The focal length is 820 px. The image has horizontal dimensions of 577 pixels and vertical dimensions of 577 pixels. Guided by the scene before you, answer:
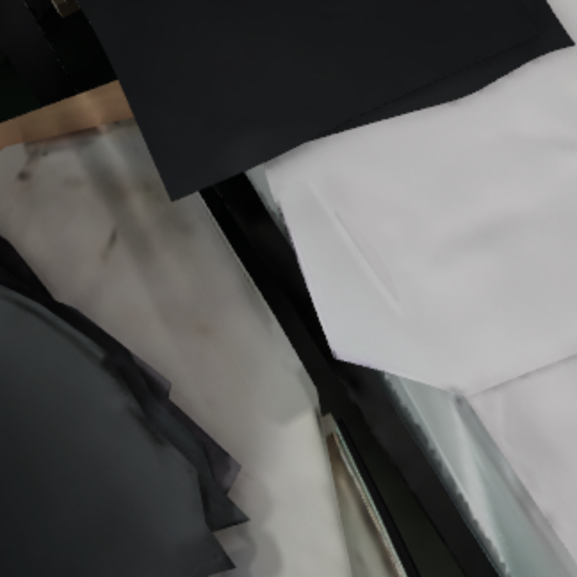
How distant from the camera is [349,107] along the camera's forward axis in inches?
24.06

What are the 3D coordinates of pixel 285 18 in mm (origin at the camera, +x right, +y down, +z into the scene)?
(-2, -217, 637)

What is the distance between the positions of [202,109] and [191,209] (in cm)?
14.3

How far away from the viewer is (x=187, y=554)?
0.624 metres

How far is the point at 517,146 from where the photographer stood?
599 mm

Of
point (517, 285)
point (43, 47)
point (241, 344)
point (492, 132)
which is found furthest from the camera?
point (43, 47)

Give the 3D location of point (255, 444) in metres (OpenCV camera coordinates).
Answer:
(-0.026, 0.125, 0.685)

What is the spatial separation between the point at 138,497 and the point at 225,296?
0.183m

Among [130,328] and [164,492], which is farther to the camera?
[130,328]

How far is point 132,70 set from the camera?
0.632m

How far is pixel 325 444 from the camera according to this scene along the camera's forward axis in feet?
2.239

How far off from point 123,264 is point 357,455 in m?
0.260

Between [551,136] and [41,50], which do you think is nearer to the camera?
[551,136]

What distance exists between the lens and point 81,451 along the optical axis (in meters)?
0.633

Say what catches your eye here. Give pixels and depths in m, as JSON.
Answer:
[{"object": "white sheet", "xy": [561, 262], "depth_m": 0.569}]

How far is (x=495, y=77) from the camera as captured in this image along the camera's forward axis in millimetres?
613

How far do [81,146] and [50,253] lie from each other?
10.9 cm

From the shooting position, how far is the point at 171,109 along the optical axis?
620mm
